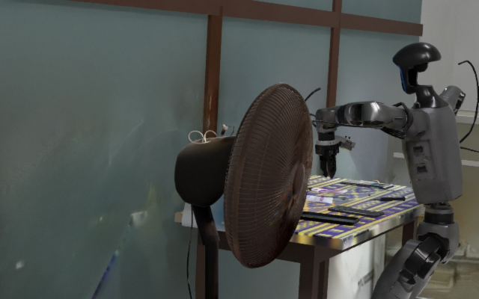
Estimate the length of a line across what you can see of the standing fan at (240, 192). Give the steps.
True size ≈ 30.3 cm
Edge pixels: (191, 206), (311, 173)
Size in the image = √((311 - 191)² + (206 - 173)²) = 124 px
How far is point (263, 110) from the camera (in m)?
2.055
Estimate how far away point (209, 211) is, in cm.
226.3
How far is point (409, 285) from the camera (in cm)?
274.2
